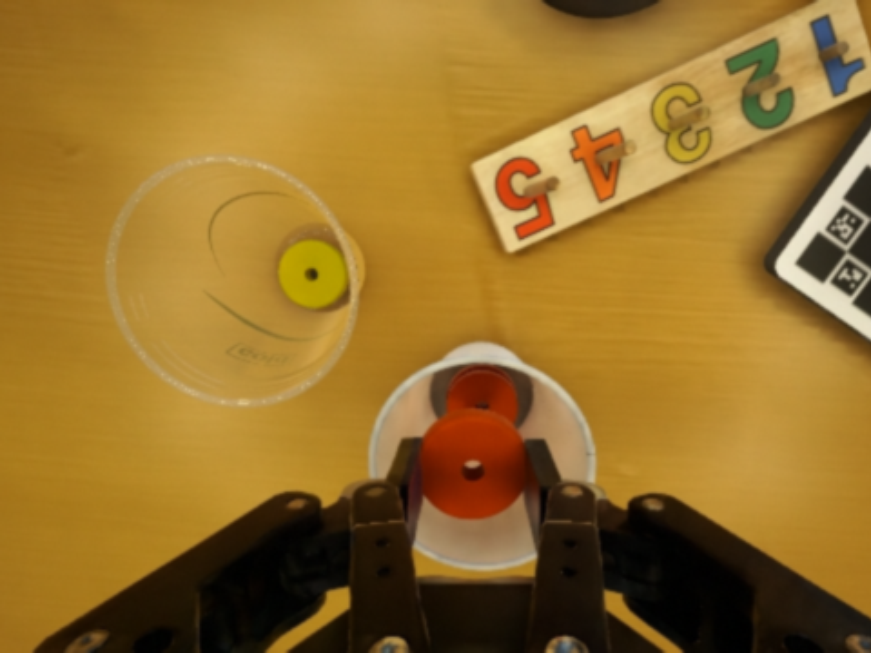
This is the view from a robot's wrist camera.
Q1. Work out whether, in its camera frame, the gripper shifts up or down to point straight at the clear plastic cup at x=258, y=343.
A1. up

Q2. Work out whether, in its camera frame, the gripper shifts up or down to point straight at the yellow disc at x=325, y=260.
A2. up

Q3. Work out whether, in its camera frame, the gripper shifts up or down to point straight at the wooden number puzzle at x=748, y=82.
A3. up

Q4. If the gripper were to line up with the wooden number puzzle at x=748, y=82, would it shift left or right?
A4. right

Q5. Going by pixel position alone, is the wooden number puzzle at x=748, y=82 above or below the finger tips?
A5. above

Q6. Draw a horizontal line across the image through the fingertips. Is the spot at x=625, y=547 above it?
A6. no

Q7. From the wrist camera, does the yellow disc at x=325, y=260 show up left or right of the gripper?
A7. left

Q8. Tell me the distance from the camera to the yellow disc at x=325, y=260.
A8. 0.283 metres

